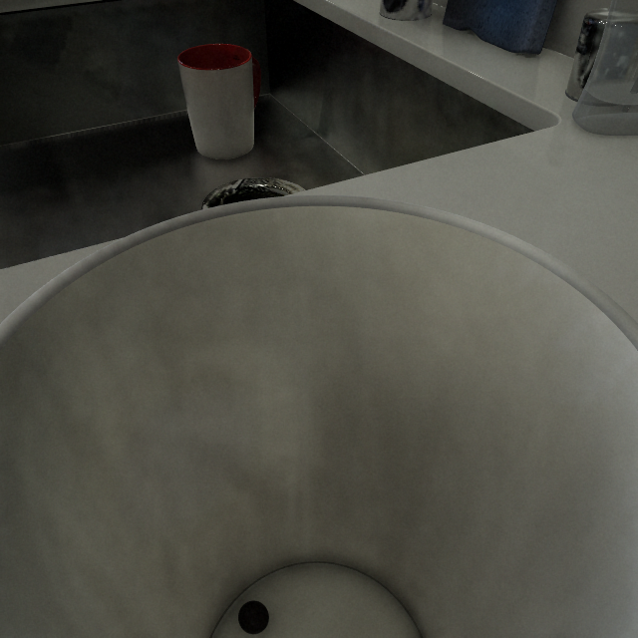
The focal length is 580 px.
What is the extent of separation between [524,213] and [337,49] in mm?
436

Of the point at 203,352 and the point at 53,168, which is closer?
the point at 203,352

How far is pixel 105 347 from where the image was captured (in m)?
0.096

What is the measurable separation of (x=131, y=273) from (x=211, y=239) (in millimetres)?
15

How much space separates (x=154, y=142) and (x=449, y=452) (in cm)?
73.5

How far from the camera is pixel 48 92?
74.2 centimetres

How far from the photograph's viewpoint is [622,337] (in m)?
0.079

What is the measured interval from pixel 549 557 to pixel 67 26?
808 millimetres

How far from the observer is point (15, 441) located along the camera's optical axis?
0.079 metres

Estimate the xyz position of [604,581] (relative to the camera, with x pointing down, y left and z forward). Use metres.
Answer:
(0.033, -0.036, 0.074)

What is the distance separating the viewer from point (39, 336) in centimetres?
8.4

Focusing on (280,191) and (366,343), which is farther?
(280,191)

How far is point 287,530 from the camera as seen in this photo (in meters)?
0.153

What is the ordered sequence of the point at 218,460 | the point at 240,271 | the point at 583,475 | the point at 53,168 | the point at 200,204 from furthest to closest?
1. the point at 53,168
2. the point at 200,204
3. the point at 218,460
4. the point at 240,271
5. the point at 583,475

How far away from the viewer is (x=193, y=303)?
107 mm

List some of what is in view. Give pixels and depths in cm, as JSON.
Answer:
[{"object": "white mug", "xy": [228, 69], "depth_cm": 64.9}]

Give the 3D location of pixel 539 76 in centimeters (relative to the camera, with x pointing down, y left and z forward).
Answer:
(-19.2, -17.5, 46.0)

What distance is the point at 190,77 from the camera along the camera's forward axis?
65.7 centimetres
